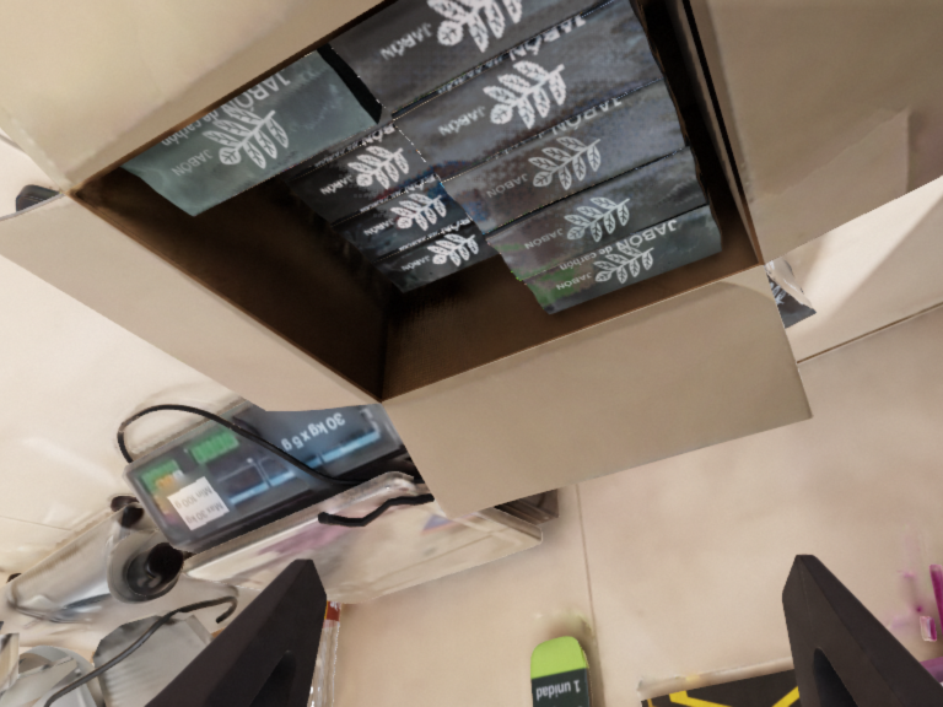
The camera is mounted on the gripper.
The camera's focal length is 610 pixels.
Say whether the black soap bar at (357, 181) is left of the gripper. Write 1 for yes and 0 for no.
1
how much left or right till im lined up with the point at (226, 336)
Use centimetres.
left: 18
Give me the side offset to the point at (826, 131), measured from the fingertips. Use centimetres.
right: 11
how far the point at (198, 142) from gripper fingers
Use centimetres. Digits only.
22
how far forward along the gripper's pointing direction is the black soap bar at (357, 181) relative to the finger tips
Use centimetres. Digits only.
26
